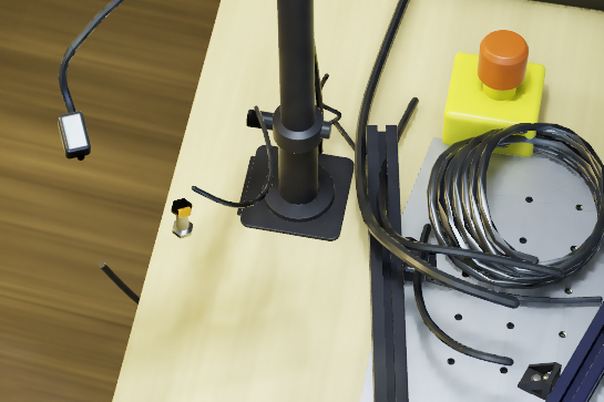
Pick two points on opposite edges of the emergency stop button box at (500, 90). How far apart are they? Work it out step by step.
Physical span ≈ 7.4 cm
Edge pixels: (449, 83), (541, 97)
Apparent span = sqrt((541 - 449)^2 + (97 - 83)^2) = 93 px
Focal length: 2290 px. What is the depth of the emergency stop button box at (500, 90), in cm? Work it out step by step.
Distance from the camera = focal length * physical span / apparent span = 2290 * 7.4 / 93 = 182.2 cm
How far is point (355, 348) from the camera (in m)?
1.755
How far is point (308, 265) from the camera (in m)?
1.802
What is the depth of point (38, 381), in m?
2.801
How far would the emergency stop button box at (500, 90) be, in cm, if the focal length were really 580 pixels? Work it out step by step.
Distance from the camera = focal length * physical span / apparent span = 580 * 7.4 / 93 = 46.2 cm
